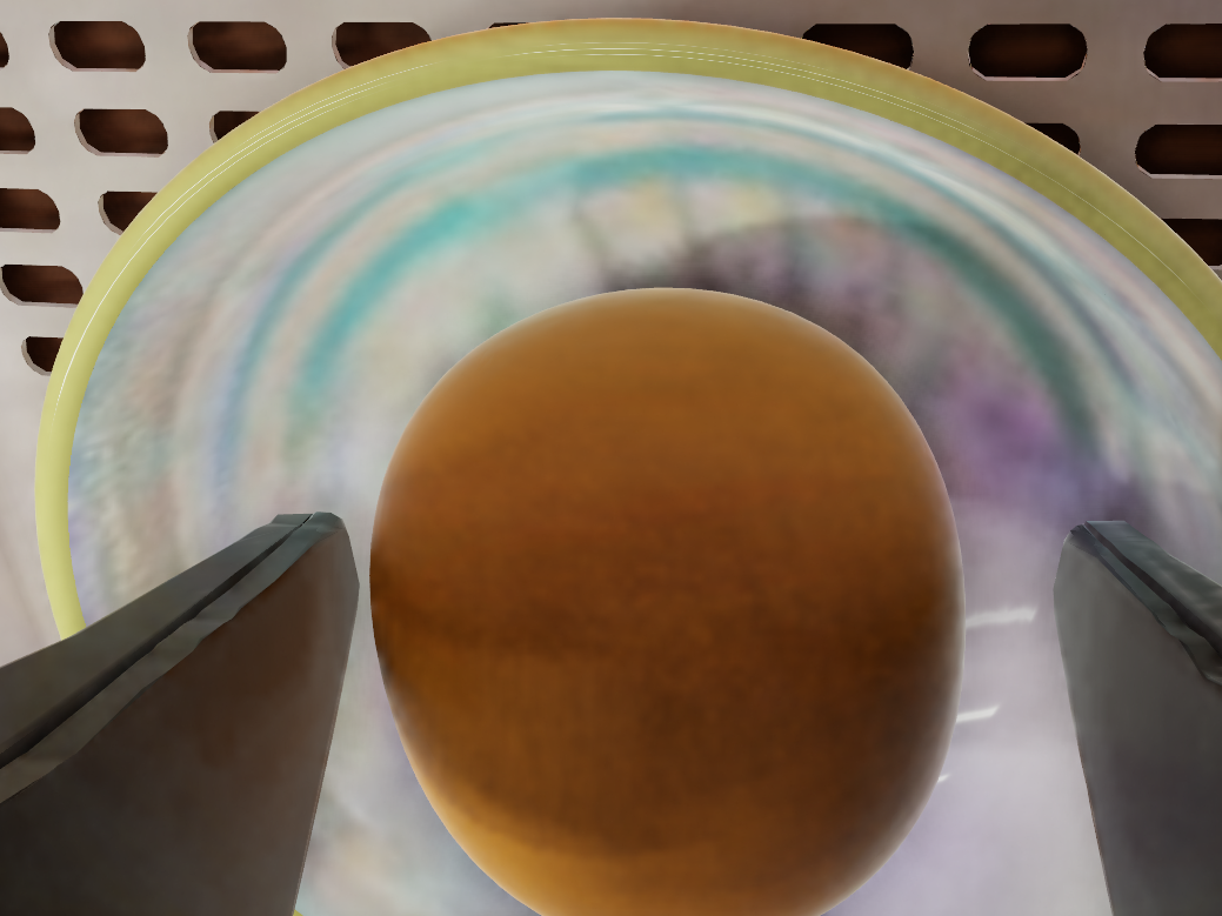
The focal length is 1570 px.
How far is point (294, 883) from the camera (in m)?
0.136
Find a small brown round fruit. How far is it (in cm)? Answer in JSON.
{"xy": [588, 529], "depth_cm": 12.2}
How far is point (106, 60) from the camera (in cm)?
17.4
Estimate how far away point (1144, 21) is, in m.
0.142
